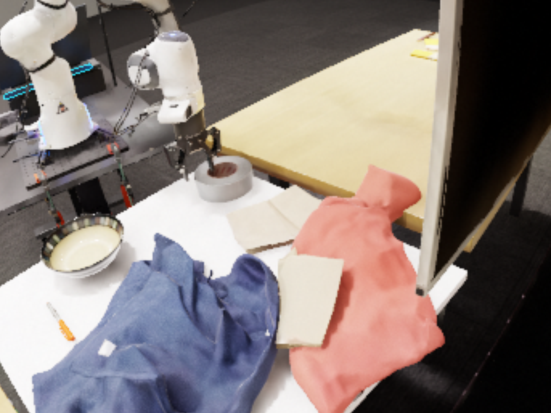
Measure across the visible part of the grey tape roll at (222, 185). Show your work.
True size ≈ 14.5 cm
Edges: (194, 179), (253, 179)
Size in pixels = 253 - 194 = 59 px
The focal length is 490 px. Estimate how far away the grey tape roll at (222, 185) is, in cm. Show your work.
Depth = focal length * true size / size in pixels = 490 * 14.5 / 59 = 120.4 cm
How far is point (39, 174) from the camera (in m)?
1.084
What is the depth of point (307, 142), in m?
1.329
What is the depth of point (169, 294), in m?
0.824
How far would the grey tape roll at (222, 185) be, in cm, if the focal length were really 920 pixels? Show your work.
Depth = focal length * true size / size in pixels = 920 * 14.5 / 59 = 226.1 cm
